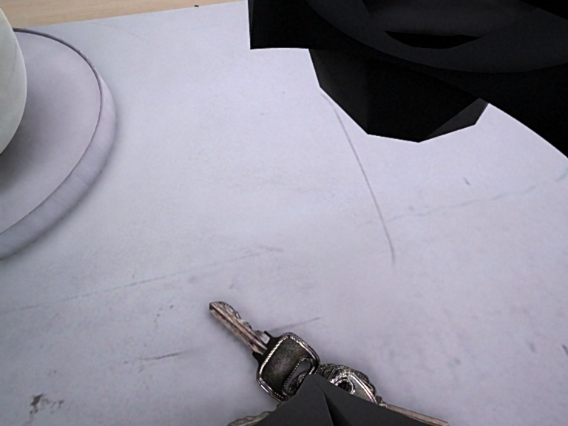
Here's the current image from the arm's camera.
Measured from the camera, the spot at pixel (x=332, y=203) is 16 cm away.
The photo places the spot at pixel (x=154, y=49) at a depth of 21 cm.
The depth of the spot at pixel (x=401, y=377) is 12 cm.
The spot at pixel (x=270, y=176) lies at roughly 16 cm from the camera.
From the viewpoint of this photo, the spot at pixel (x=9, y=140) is 14 cm away.
